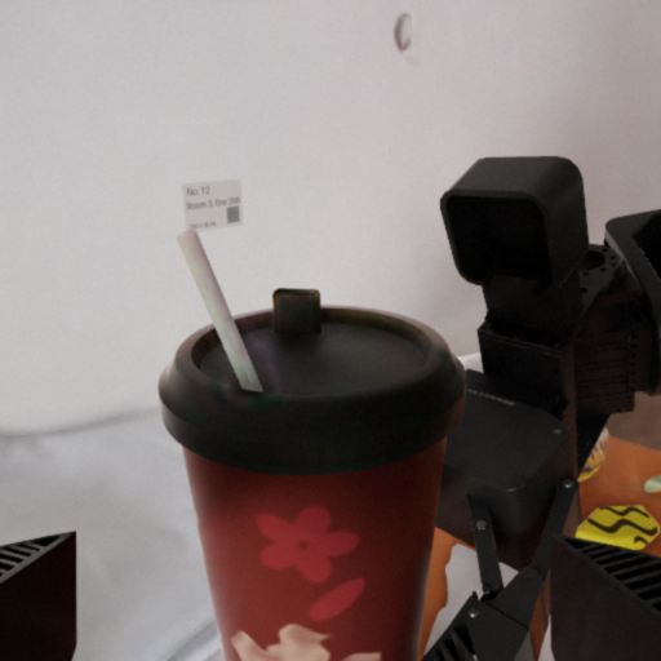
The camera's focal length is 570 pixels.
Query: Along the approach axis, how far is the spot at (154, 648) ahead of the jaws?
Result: 7.4 inches
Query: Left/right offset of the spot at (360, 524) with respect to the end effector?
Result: 0.4 inches right
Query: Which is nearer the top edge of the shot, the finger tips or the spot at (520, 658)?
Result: the finger tips
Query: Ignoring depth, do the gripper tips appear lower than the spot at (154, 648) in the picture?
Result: no
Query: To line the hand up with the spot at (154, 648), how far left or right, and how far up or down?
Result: 3.8 inches left and 5.0 inches down
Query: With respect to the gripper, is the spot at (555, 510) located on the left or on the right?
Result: right
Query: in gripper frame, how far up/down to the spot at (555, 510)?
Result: 0.6 inches down
